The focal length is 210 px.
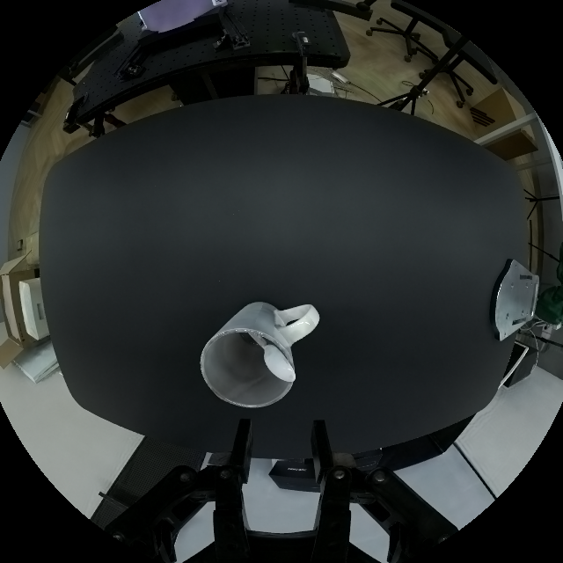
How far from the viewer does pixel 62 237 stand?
0.278 meters

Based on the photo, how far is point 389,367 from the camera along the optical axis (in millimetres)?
308

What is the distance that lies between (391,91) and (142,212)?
5.292ft

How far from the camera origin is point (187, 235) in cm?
28.0

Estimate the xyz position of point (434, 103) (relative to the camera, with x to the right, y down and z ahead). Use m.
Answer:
(1.127, -1.316, 0.855)

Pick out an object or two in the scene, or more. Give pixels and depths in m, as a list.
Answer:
- white mug (233, 359): 0.237 m
- black stand (415, 90): 0.425 m
- metal mounting plate (514, 293): 0.270 m
- white spoon (287, 373): 0.165 m

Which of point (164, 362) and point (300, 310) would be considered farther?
point (164, 362)

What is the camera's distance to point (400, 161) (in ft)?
0.855

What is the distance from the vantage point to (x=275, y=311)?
0.259 m

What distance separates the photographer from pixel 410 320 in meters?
0.296

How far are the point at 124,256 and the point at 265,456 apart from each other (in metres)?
0.477

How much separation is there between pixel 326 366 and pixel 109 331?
1.327 ft

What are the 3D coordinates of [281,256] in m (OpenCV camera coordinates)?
(0.001, -0.034, 0.284)

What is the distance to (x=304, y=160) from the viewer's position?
0.264m

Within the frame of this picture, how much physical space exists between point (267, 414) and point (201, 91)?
28.22 inches

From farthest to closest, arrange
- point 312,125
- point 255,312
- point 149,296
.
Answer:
point 149,296
point 312,125
point 255,312

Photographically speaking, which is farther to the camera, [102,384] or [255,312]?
[102,384]

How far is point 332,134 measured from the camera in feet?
0.844
